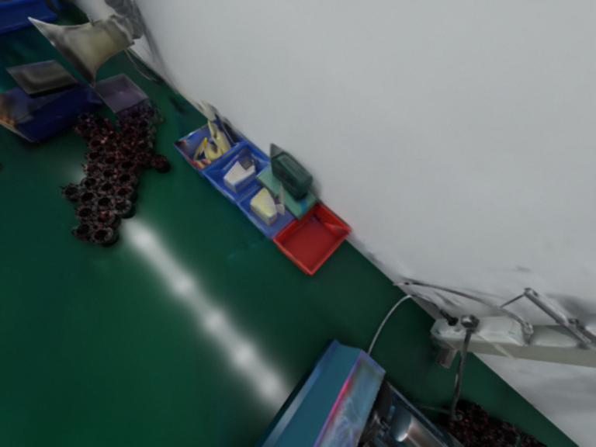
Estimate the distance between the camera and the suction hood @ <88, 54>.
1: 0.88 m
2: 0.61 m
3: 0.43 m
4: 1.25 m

2

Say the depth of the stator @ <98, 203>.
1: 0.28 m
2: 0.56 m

2

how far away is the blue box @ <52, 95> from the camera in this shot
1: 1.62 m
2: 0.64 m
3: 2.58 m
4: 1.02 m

2

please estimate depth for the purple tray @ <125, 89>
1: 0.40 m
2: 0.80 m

2

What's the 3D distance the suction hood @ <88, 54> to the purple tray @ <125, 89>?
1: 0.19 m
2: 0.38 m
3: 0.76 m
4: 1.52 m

1

